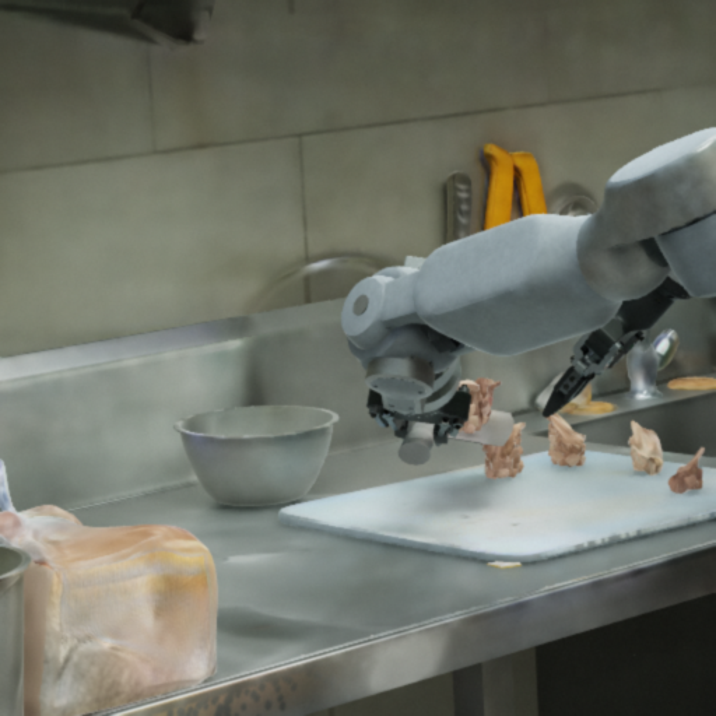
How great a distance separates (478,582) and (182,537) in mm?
379

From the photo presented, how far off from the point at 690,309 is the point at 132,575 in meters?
1.52

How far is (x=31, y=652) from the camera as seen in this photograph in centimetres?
206.6

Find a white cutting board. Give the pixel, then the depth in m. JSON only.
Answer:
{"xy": [610, 491], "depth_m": 2.758}

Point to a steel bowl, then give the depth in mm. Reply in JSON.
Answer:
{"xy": [230, 466], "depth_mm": 2808}

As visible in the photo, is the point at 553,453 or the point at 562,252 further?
the point at 553,453

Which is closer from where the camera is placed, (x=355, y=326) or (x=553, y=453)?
(x=355, y=326)

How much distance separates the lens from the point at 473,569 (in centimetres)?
249.6

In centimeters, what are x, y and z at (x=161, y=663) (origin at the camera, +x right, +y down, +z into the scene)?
(-14.7, 22.8, 211.0)

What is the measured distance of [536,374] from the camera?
3.32 metres

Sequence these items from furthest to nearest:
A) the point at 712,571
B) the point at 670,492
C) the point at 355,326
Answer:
the point at 670,492, the point at 712,571, the point at 355,326

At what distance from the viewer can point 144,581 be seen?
2.12 m

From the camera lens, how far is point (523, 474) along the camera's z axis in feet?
9.41

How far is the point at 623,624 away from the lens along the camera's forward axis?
3084mm

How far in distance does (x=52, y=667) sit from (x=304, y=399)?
1.04m

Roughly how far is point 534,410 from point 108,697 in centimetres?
130.6

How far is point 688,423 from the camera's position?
10.989ft

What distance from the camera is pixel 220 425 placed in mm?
2937

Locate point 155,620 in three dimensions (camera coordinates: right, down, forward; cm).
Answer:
(-15.1, 19.6, 211.7)
